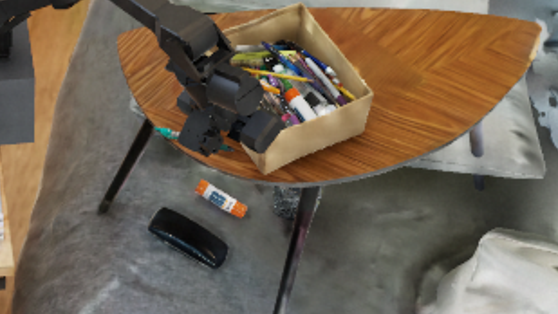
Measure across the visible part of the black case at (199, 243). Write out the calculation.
Physical span ≈ 16.2 cm
Edge pixels: (150, 219), (227, 257)
Span in pixels = √((227 - 150)² + (257 - 219)²) = 86 px
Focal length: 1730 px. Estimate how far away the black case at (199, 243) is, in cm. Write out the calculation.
Distance = focal length · physical span / span in pixels = 1730 · 16.2 / 86 = 325.9 cm
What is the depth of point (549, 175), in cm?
348.5
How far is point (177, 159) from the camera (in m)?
3.402
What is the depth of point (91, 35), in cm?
376.3
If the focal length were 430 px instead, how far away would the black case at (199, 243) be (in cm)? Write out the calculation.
Distance = focal length · physical span / span in pixels = 430 · 16.2 / 86 = 81.0 cm
